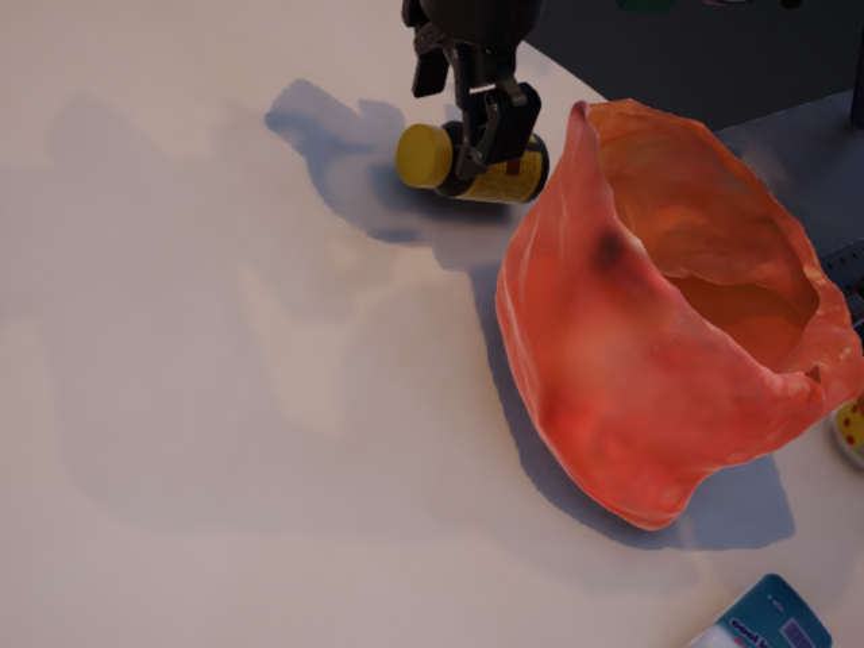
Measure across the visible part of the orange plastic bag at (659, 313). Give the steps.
Real size: about 21.1 cm
Opposite edges: (558, 162), (756, 458)
Apparent size = sqrt((756 - 558)^2 + (458 - 162)^2) = 356 px
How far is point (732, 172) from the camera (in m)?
1.049
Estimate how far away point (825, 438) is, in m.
1.209
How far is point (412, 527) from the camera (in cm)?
91.8
